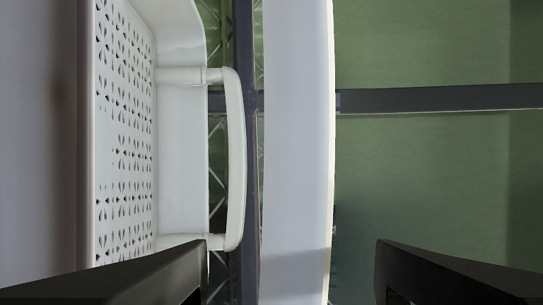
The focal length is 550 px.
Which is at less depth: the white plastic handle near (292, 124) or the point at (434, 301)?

From the camera's viewpoint, the closer of the white plastic handle near (292, 124) and the point at (434, 301) is the point at (434, 301).

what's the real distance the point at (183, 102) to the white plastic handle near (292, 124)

The segment joining the point at (183, 102) and the white plastic handle near (292, 124) has a length of 443 millimeters.

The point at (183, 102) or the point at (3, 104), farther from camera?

Depth comparison of the point at (183, 102) and the point at (3, 104): the farther is the point at (183, 102).

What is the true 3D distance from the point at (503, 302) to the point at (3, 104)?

From the point at (503, 302) to the point at (3, 104) it is 188 millimeters.

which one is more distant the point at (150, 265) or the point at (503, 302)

Looking at the point at (150, 265) and the point at (503, 302), the one further back is the point at (150, 265).

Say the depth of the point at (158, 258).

The camera is separated from the point at (158, 258) by 104 millimeters.

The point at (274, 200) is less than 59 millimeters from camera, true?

No.

